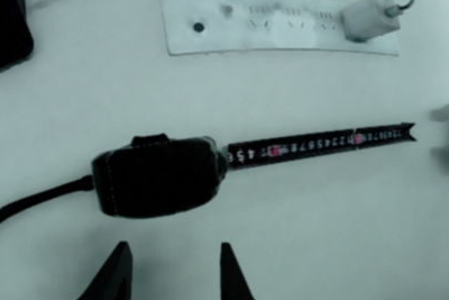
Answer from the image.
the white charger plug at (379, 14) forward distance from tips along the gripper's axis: 7.8 in.
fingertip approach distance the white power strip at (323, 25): 9.1 in.
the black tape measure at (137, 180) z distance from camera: 6.1 in.
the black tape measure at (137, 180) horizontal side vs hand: Left.
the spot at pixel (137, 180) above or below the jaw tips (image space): Above.
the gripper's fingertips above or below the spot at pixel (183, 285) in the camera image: Above.
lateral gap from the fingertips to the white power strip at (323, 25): Right by 5.4 in.
